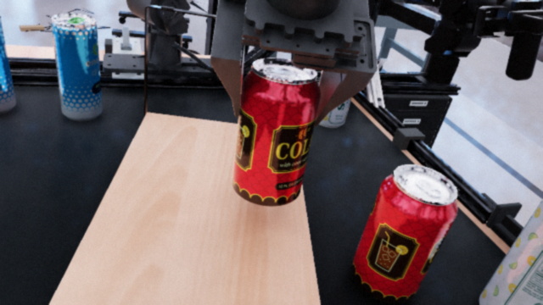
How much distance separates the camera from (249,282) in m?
0.328

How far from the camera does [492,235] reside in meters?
0.509

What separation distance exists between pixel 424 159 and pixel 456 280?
0.241 meters

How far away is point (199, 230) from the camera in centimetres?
36.8

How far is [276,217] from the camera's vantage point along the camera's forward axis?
400 mm

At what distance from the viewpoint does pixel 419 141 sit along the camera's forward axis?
0.651m

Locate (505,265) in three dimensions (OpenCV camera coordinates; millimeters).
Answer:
(209, 101, 367)

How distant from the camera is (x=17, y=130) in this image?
0.528 m

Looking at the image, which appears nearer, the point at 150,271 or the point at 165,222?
the point at 150,271

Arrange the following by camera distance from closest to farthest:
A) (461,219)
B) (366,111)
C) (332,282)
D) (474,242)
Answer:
(332,282), (474,242), (461,219), (366,111)

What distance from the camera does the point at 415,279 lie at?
1.192 ft

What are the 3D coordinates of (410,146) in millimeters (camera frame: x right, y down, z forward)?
(224, -10, 661)

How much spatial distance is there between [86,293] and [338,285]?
0.737 ft

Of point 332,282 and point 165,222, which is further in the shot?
point 332,282

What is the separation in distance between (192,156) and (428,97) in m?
0.609

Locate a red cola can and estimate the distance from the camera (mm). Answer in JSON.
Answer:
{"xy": [292, 89], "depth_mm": 313}

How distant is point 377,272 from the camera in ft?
1.204

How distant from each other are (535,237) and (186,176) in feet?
1.062
